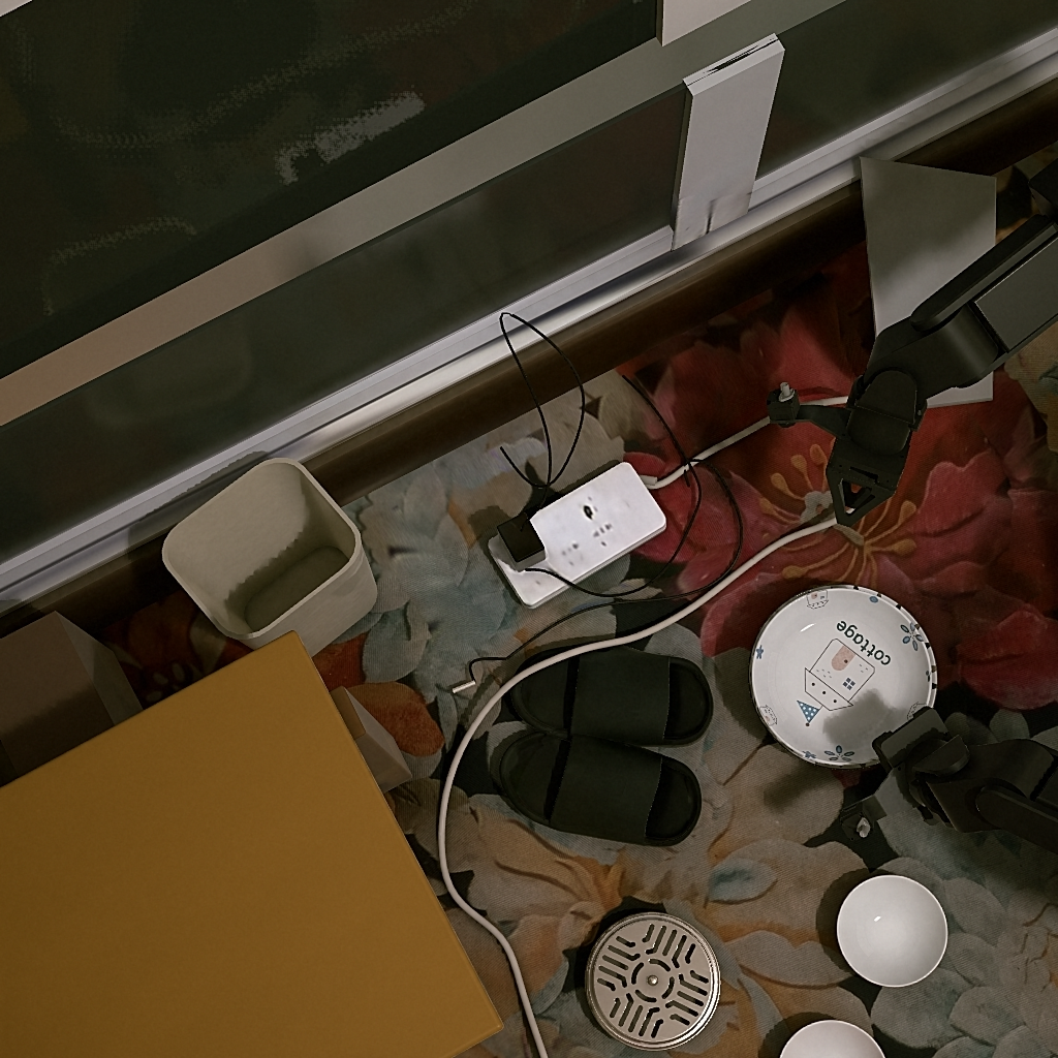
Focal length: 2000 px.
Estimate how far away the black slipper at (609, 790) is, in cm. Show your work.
Physical span ≈ 21.6 cm
Edges: (499, 763), (700, 813)
Apparent span = √((700 - 499)² + (813 - 763)²) = 207 px
Depth = focal length · physical span / apparent span = 2000 · 21.6 / 207 = 208.7 cm
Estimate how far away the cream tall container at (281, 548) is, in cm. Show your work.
Physical span ≈ 17.0 cm
Edges: (210, 620), (341, 510)
Apparent span = √((341 - 210)² + (620 - 510)²) = 171 px
Depth = focal length · physical span / apparent span = 2000 · 17.0 / 171 = 198.8 cm
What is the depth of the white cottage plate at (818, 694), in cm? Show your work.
Physical span ≈ 18.2 cm
Edges: (779, 738), (898, 608)
Apparent span = √((898 - 779)² + (738 - 608)²) = 176 px
Depth = focal length · physical span / apparent span = 2000 · 18.2 / 176 = 206.8 cm
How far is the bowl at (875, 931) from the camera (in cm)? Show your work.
Physical span ≈ 11.0 cm
Edges: (892, 875), (892, 986)
Apparent span = 986 - 875 = 111 px
Depth = focal length · physical span / apparent span = 2000 · 11.0 / 111 = 198.2 cm
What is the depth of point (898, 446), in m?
1.851
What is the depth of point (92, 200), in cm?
153.4
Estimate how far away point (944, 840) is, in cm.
208.4
